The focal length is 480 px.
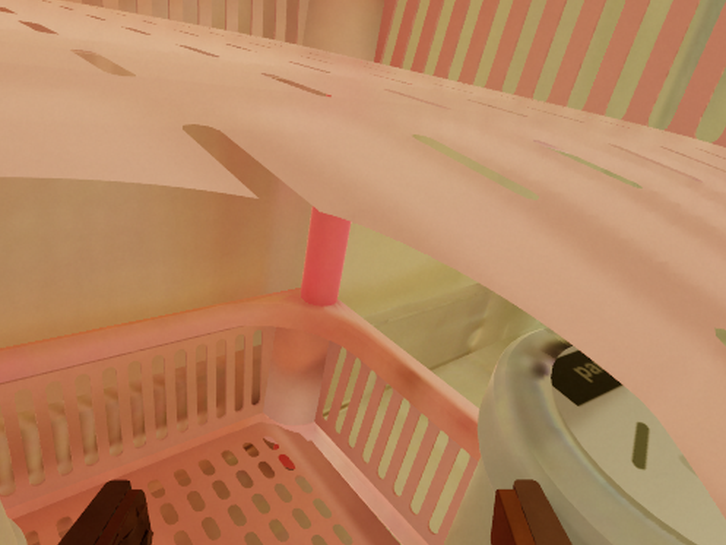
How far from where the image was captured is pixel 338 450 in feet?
1.109

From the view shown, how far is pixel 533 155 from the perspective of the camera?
0.036 m

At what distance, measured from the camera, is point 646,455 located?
9.2 cm

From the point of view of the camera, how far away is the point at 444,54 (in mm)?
223

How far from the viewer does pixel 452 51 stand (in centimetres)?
22.0

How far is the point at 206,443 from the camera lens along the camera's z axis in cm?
32.6

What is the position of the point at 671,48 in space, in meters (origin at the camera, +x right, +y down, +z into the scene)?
(0.103, -0.075, 0.158)

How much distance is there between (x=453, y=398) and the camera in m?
0.268

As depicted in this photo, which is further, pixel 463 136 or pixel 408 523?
pixel 408 523

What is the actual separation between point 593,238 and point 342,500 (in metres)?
0.313

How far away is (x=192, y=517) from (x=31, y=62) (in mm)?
288

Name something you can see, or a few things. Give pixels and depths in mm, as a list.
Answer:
- pink basket rack (653, 297): 22 mm

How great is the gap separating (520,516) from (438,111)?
2.53 inches

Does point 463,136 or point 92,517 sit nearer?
point 463,136

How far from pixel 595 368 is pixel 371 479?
0.775 ft

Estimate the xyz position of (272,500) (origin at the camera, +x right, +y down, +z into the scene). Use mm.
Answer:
(-53, 134, 283)

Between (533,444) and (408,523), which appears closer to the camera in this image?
(533,444)

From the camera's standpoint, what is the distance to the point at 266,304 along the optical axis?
1.057ft
